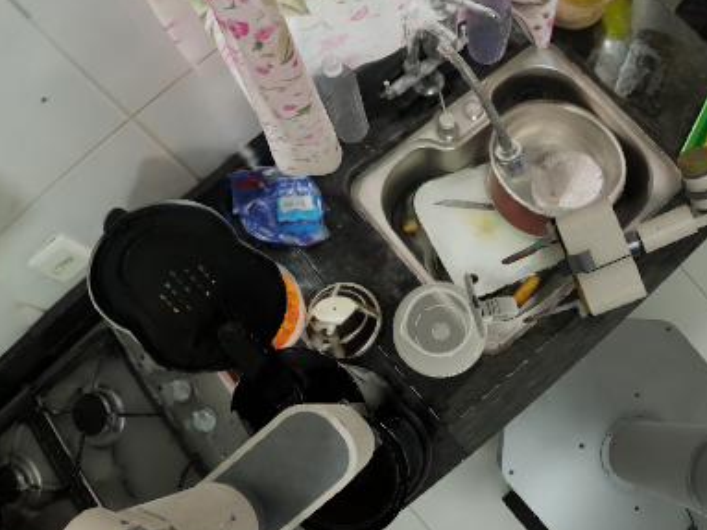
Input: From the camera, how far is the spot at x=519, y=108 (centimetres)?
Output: 116.9
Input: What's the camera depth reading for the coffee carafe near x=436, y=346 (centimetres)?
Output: 104.5
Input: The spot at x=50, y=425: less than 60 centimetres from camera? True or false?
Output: false
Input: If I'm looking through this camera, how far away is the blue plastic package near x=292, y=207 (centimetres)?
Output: 110.9
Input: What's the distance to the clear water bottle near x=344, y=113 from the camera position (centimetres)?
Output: 102.2
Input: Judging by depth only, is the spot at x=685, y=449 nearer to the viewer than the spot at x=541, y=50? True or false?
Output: true
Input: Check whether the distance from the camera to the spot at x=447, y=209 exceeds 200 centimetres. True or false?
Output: false
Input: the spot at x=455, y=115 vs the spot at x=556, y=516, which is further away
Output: spot at x=556, y=516
